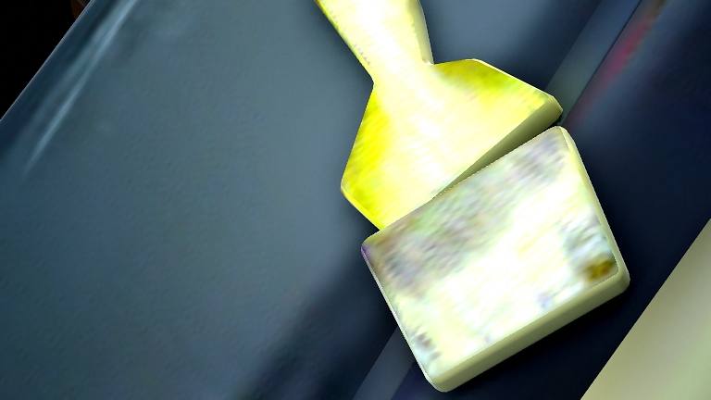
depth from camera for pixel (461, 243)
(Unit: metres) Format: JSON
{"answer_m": 0.671}
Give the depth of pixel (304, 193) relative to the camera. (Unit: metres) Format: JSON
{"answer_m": 0.718}
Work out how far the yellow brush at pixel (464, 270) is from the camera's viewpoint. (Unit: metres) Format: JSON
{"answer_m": 0.667}
